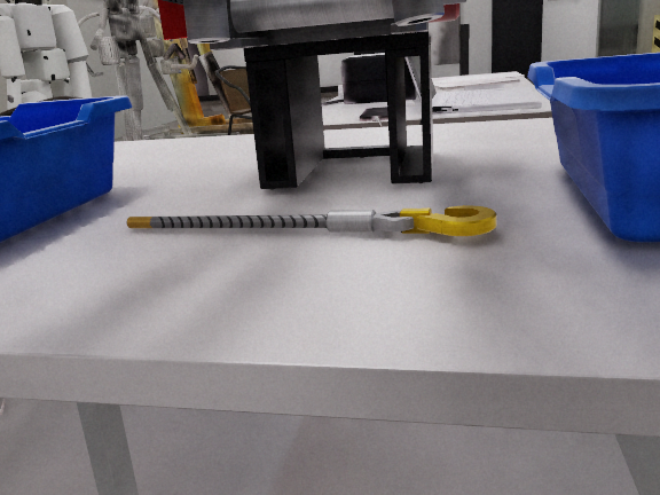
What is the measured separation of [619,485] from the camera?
47.12 inches

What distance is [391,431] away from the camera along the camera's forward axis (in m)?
1.41

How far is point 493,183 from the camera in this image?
0.45 metres

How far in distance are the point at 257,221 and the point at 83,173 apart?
0.18 metres

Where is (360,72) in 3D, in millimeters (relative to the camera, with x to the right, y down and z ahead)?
(82, -473, 1668)

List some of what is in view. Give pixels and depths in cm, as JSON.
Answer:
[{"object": "winch", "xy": [293, 158], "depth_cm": 46.7}, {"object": "cable", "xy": [463, 215], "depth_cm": 34.9}, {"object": "blue bin", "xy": [67, 150], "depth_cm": 44.4}]

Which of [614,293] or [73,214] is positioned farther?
[73,214]

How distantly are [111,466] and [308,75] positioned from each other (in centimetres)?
59.8

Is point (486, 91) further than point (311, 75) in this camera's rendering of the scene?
Yes

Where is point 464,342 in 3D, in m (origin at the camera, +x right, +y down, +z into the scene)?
(0.049, 0.034, 0.225)

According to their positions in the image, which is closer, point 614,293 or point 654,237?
point 614,293

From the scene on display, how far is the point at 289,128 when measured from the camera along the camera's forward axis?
1.507ft

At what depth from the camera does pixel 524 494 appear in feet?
3.90

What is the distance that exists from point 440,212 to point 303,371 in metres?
0.20

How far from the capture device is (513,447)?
1.32 m

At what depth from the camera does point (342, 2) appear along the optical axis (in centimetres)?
38.6

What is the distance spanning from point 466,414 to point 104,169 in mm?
392

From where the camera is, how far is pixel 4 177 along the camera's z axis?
0.38 m
